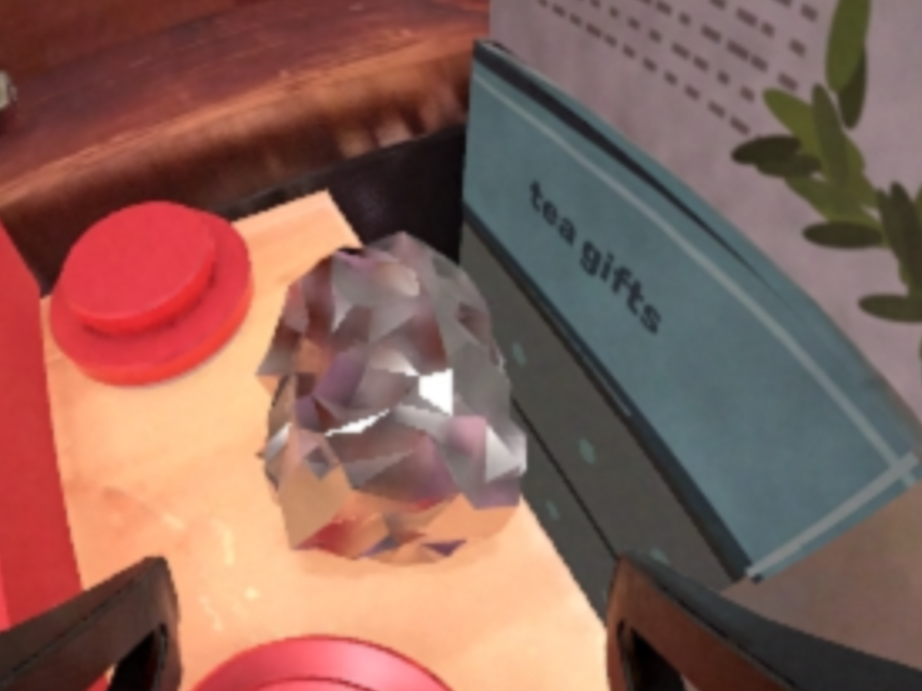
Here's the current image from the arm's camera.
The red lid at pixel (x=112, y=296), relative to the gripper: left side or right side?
Left.
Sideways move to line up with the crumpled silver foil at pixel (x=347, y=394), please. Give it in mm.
Left 11 mm.
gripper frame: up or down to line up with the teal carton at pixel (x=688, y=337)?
Down.
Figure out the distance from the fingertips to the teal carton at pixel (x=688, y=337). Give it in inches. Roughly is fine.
9 in.
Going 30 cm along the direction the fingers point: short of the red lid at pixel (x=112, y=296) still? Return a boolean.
False
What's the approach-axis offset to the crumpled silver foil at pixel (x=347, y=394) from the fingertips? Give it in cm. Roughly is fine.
7 cm.
